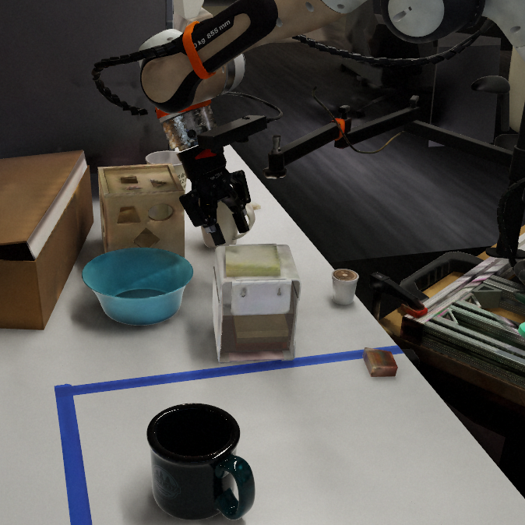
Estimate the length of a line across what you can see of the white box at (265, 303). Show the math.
Actual size: about 13.0 cm
Edges: (212, 303), (298, 303)
Size in pixels = 298 - 212 = 86 px
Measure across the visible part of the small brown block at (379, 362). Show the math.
Actual size: about 4.6 cm
Edges: (364, 362), (395, 362)
Size in pixels = 395 - 364 = 31 px
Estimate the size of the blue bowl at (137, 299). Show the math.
Actual size: about 15.3 cm
Edges: (87, 286), (185, 286)
Size in pixels = 185 - 87 = 98 px
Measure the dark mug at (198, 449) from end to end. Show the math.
Actual size: about 13.1 cm
Edges: (194, 403), (206, 518)
Size in pixels = sqrt((206 - 194)^2 + (518 - 403)^2) = 116 px
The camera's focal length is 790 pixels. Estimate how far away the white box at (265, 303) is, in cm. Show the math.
Depth = focal length * actual size / size in pixels = 790 * 13.0 / 86 = 119.4 cm
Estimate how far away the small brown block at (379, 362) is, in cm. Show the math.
Depth = focal length * actual size / size in pixels = 790 * 4.6 / 31 = 117.2 cm
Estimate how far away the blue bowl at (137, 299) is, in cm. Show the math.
Depth = focal length * actual size / size in pixels = 790 * 15.3 / 98 = 123.3 cm
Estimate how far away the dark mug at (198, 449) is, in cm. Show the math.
Depth = focal length * actual size / size in pixels = 790 * 13.1 / 116 = 89.2 cm
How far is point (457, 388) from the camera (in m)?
1.280
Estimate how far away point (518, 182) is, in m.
1.372
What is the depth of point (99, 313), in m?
1.289
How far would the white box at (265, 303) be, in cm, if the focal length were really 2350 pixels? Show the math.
Depth = focal length * actual size / size in pixels = 2350 * 13.0 / 86 = 355.2 cm
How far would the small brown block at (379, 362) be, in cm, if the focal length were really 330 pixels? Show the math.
Depth = focal length * actual size / size in pixels = 330 * 4.6 / 31 = 49.0 cm
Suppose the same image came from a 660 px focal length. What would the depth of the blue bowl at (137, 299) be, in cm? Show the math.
Depth = focal length * actual size / size in pixels = 660 * 15.3 / 98 = 103.0 cm
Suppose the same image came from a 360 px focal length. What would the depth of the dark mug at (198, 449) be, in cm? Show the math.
Depth = focal length * actual size / size in pixels = 360 * 13.1 / 116 = 40.7 cm
